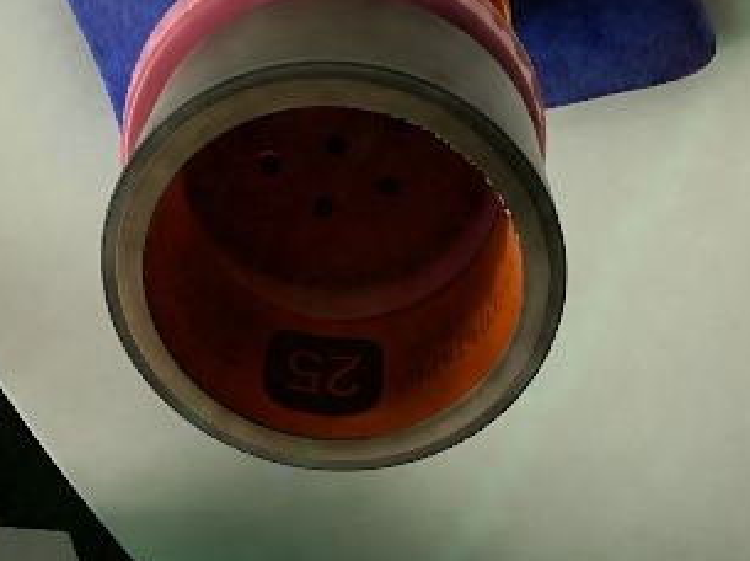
Input: camera to the tape roll distance pls
[A] 71 mm
[B] 611 mm
[C] 145 mm
[D] 298 mm
Output: C
Input: 110 mm of clearance, enough for the tape roll?
[A] Yes
[B] No
Output: A
